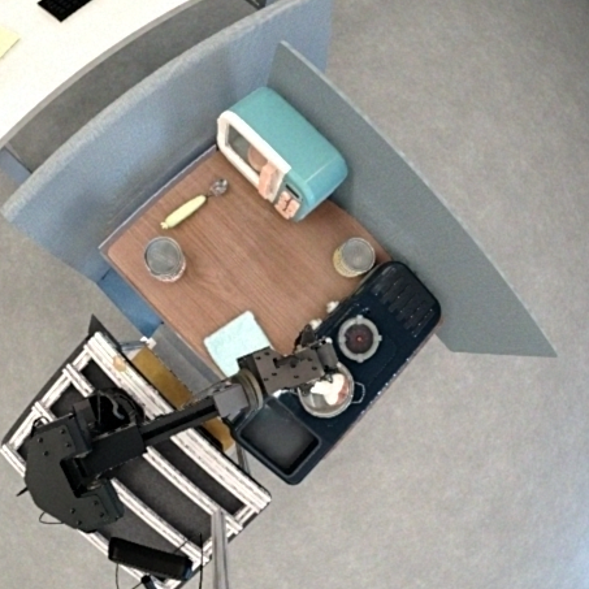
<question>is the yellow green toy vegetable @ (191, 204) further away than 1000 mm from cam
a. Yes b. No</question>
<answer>b</answer>
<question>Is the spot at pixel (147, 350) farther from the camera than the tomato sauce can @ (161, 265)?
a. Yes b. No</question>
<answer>a</answer>
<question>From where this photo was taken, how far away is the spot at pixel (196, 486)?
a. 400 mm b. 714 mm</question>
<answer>b</answer>
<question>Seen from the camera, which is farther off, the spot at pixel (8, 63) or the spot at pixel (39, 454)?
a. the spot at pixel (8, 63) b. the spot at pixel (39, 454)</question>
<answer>a</answer>
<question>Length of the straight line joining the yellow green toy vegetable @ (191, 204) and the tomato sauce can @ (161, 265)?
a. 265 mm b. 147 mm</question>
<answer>b</answer>
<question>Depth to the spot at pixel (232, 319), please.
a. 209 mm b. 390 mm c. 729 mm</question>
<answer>c</answer>
